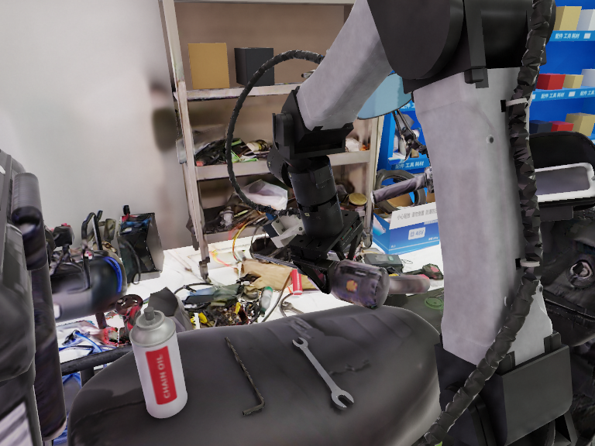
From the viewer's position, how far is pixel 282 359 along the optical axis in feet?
2.108

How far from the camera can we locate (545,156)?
0.908 metres

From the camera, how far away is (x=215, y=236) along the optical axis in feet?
7.481

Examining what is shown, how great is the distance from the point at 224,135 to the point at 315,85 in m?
2.098

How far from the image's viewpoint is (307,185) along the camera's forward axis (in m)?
0.509

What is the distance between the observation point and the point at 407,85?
28.5cm

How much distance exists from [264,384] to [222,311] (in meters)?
1.516

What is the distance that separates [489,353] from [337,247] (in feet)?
1.046

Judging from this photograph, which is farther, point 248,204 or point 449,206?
point 248,204

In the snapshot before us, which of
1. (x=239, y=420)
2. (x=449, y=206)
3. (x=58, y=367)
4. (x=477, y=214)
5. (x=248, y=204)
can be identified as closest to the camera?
(x=477, y=214)

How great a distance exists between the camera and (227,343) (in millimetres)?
635

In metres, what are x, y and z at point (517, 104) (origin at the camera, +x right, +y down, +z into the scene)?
(0.134, -0.072, 0.242)

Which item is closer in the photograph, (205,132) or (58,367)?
(58,367)

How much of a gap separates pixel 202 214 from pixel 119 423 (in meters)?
1.751

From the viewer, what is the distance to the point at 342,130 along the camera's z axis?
0.475 metres

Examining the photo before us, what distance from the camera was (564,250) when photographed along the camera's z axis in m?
0.908

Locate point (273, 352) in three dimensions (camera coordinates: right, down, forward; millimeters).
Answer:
(-40, 214, 654)
